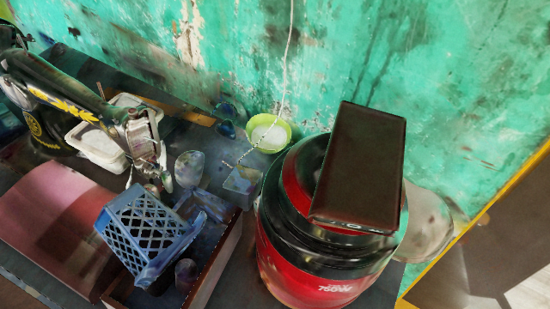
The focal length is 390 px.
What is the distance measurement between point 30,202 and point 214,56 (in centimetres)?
42.3

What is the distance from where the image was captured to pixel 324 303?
54.4 cm

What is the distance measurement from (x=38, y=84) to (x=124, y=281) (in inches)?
13.21

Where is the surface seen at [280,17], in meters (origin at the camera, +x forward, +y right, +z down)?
(0.656, 0.009, -0.228)

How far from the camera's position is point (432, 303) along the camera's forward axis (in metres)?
1.293

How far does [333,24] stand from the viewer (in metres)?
0.615

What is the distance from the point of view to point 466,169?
0.665m

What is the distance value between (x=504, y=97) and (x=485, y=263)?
25.22 inches

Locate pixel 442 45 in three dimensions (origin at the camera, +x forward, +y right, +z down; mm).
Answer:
(550, 233, -152)

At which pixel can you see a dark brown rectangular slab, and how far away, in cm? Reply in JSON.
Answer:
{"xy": [364, 142], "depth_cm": 47.7}

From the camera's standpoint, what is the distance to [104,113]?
0.597m

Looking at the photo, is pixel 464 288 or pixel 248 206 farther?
pixel 464 288

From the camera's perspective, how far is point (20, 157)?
73.9 cm

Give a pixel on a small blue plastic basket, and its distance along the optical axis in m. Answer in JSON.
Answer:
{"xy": [125, 197], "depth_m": 0.529}

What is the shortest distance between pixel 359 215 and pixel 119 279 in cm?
35.9

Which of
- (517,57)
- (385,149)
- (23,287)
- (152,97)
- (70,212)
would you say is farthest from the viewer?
(23,287)

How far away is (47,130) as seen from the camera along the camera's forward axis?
0.700 metres

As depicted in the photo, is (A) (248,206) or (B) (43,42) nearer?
(A) (248,206)

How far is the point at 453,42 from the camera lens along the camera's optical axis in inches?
21.25
